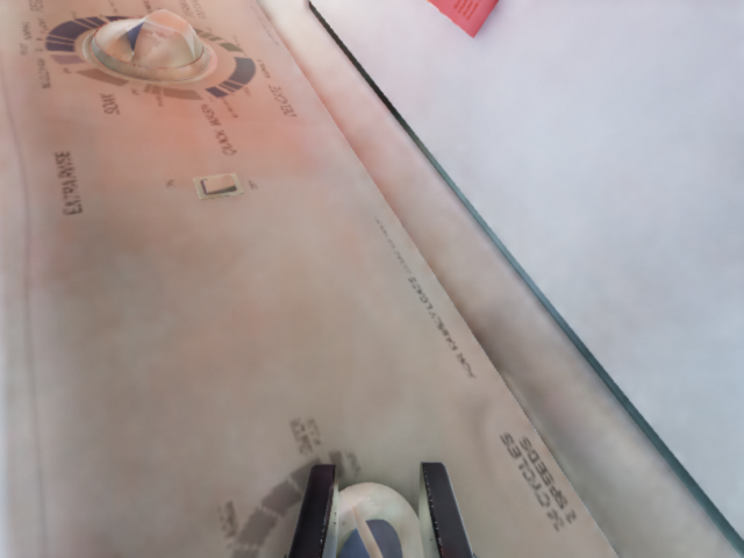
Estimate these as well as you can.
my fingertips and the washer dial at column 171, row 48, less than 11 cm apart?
No

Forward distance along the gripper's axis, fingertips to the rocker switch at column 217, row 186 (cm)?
8.6 cm

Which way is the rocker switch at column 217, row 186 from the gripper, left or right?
Left

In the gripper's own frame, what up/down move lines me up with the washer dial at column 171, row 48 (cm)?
Up: 17.7 cm

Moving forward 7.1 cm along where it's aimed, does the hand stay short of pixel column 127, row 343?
No

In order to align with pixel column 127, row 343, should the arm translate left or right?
Left

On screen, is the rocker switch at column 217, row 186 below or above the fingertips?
Above

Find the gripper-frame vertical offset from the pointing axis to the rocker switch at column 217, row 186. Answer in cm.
Up: 9.5 cm

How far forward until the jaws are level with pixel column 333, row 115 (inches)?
6.9 in

